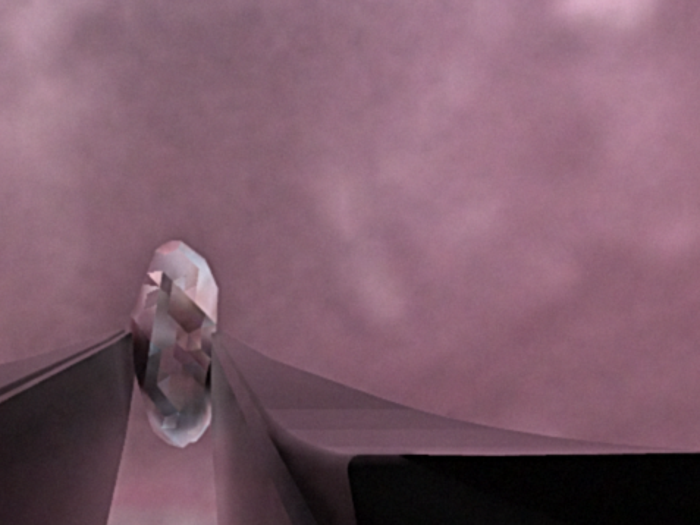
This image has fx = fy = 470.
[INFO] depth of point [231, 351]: 6.3 cm
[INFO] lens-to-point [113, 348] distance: 6.9 cm
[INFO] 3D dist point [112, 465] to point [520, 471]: 6.5 cm
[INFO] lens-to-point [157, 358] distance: 8.3 cm
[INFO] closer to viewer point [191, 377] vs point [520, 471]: point [520, 471]
